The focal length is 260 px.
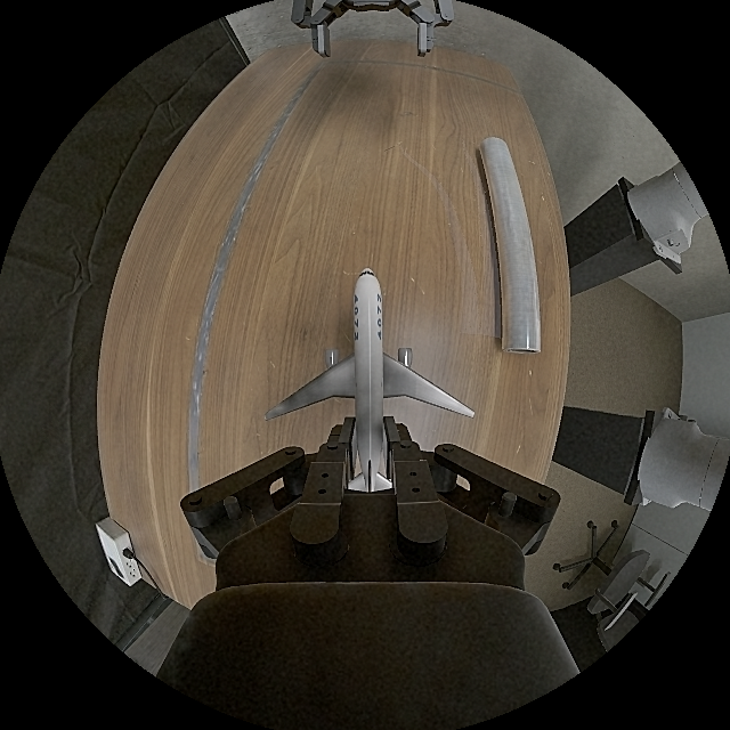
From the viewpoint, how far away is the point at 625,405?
107.5 centimetres

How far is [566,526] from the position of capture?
1064mm

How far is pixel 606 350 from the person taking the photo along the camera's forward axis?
109.6cm

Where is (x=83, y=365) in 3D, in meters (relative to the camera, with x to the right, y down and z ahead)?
(-0.479, 0.001, 0.253)

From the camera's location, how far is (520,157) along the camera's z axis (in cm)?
27.6

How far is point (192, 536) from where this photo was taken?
27.4 centimetres

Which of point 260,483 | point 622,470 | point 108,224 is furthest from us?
point 622,470

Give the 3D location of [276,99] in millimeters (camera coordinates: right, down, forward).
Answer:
(-176, -528, 298)

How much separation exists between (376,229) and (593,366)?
5.130ft

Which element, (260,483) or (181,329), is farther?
(181,329)

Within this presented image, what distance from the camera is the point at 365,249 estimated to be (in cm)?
27.8

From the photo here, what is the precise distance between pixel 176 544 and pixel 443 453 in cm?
46.7

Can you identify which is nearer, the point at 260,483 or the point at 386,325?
the point at 260,483

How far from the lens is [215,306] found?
283mm

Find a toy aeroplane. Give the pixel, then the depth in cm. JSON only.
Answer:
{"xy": [362, 379], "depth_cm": 14.3}

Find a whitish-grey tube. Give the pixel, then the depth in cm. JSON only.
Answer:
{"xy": [508, 273], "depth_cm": 23.6}

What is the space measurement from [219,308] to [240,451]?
0.579 feet

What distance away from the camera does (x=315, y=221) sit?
282 millimetres

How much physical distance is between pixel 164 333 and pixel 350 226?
29.0 cm
